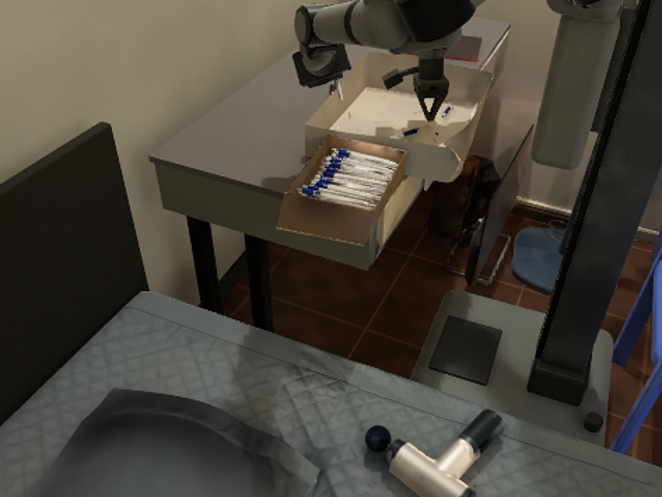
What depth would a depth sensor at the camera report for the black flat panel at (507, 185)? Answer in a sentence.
The black flat panel at (507, 185) sits 2.001 m from the camera.

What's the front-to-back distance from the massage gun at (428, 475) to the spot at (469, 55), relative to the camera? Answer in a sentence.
How much farther the spot at (469, 55) is than the massage gun at (428, 475) from the camera: 0.797 m.

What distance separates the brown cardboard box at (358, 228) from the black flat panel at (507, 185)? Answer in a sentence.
A straight line from the brown cardboard box at (358, 228) to the black flat panel at (507, 185) would be 1.017 m long.

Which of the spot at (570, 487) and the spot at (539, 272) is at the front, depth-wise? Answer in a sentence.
Measured from the camera, the closer of the spot at (570, 487) and the spot at (539, 272) is the spot at (570, 487).

